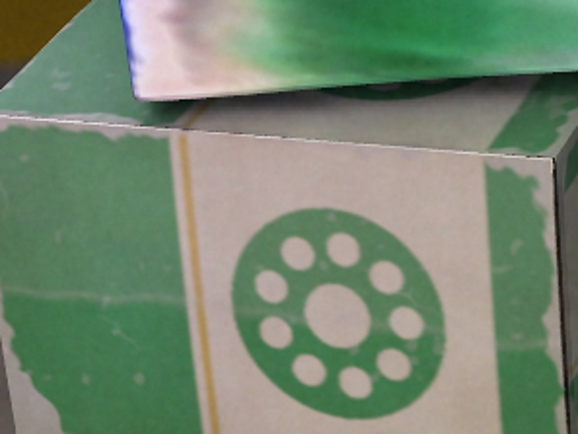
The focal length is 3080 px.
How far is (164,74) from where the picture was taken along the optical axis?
1.045 feet

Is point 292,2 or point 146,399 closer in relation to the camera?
point 292,2

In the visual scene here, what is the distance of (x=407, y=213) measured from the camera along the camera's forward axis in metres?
0.313

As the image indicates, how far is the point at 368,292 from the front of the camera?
319 mm

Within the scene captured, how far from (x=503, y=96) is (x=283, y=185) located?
0.025 meters

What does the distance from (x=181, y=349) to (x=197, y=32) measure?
36mm

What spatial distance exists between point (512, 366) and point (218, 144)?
3.8cm

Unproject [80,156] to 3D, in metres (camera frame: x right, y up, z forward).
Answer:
(-0.022, 0.006, 0.325)

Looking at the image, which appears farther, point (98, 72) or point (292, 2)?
point (98, 72)

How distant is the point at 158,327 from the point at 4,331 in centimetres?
1.9

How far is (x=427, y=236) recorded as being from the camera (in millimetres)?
313

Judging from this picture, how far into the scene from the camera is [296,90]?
32.6 cm

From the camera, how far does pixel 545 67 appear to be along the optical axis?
1.040ft

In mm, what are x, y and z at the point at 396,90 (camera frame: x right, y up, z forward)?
(11, 13, 324)

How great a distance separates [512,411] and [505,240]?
0.065 feet

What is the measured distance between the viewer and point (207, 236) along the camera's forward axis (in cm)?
32.3

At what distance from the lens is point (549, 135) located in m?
0.310

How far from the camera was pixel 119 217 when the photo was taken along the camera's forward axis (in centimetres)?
32.6

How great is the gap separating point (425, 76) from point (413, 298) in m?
0.023

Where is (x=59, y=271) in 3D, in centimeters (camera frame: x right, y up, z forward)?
(-2.5, -0.6, 33.2)

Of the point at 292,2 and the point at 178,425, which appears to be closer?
the point at 292,2
